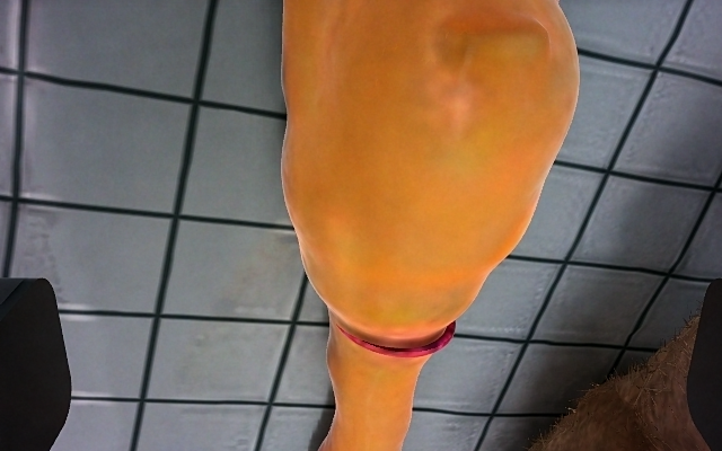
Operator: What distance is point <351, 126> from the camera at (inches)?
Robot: It's 6.6 in away.
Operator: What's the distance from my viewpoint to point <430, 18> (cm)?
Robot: About 15.2 cm from the camera.
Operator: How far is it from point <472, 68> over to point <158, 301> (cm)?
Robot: Estimated: 13.7 cm.
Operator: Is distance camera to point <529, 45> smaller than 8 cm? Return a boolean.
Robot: False
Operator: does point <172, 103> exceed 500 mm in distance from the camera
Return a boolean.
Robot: False
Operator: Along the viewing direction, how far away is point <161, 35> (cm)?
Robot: Its depth is about 19.7 cm.
